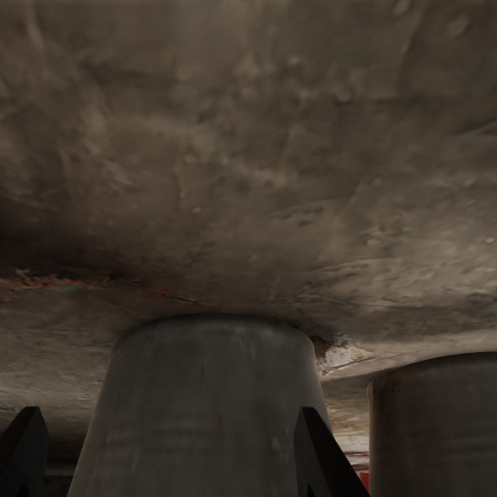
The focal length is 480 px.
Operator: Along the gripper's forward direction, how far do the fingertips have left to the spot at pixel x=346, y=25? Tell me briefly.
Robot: Roughly 0.172 meters ahead of the tips.
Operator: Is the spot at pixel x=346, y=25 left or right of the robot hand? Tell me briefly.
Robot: The spot at pixel x=346, y=25? right.
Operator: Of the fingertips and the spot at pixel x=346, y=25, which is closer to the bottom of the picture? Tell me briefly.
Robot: The fingertips are closer to the bottom edge than the spot at pixel x=346, y=25.
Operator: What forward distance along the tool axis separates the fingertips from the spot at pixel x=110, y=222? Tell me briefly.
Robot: 0.218 meters from the fingertips.
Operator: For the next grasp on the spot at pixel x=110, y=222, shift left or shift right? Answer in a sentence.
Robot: The answer is left.
